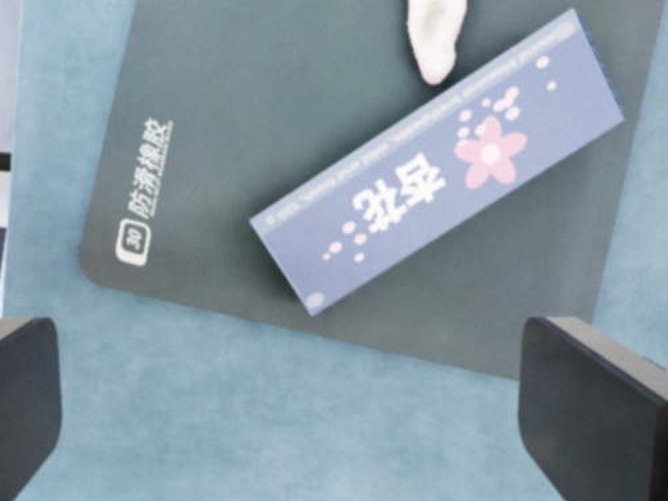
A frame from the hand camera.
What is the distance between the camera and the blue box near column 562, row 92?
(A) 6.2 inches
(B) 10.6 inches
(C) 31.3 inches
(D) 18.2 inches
B
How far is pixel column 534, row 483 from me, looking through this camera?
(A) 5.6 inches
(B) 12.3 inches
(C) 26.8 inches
B
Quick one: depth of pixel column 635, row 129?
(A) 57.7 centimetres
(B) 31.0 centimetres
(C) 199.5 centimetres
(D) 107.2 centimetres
B
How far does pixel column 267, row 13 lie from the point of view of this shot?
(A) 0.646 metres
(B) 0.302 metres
B
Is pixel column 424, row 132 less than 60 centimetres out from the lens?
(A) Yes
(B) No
A
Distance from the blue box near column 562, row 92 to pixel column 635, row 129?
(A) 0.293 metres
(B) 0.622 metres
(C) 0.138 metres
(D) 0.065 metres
D
